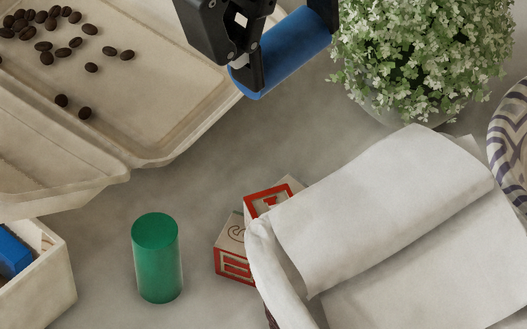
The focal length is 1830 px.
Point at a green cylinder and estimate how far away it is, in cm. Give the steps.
Position in the image: (164, 267)
Opposite edges: (134, 261), (180, 255)
Span in the image = sqrt((180 - 134)**2 + (261 - 255)**2) = 46 px
Actual span ~ 2.8 cm
Depth = focal length * actual span / span in the image = 1830 * 2.8 / 46 = 111.4 cm
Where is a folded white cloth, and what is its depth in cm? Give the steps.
Position in the image: (352, 234)
Opposite edges: (290, 258), (462, 148)
Span in the image = sqrt((462 - 290)**2 + (258 - 148)**2) = 204 px
Actual span ~ 12.2 cm
Depth = focal length * actual span / span in the image = 1830 * 12.2 / 204 = 109.4 cm
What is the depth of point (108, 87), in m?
1.24
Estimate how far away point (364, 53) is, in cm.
115.7
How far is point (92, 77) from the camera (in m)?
1.25
